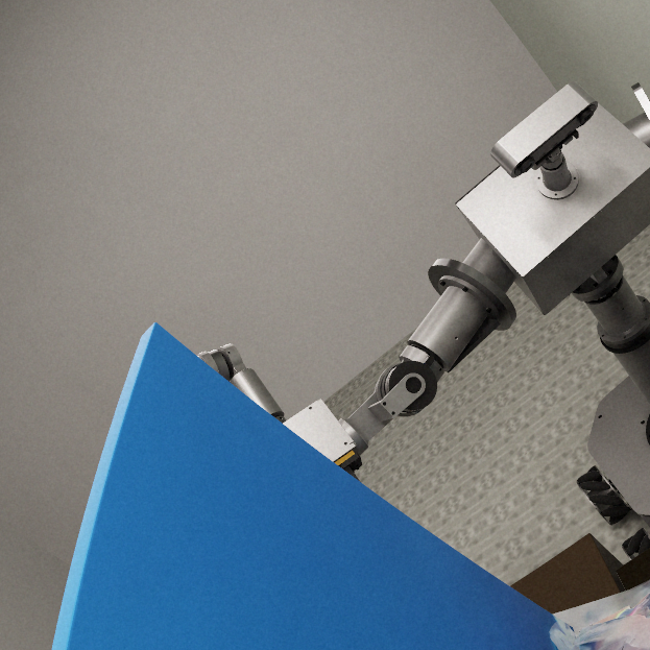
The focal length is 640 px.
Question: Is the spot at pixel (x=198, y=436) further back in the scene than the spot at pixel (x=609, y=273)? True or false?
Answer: false

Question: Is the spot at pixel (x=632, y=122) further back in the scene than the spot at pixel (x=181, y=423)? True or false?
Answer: true

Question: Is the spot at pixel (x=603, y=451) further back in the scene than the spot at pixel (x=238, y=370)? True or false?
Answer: true

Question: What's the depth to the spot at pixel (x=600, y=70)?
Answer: 198.3 centimeters

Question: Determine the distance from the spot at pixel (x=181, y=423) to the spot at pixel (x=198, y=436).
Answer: 1.8 centimeters

